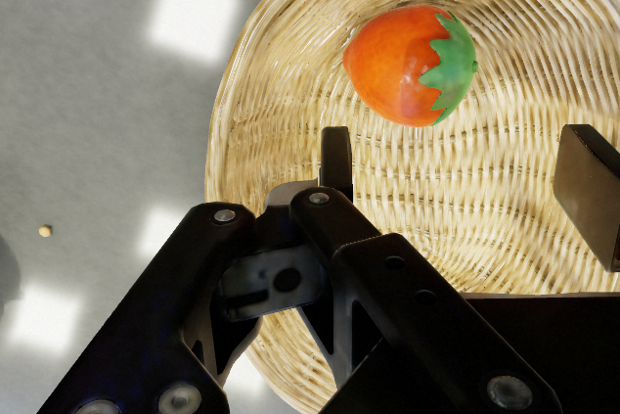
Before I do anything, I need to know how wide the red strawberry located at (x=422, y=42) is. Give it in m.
0.044 m
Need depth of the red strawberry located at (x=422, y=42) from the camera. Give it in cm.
20.4 cm
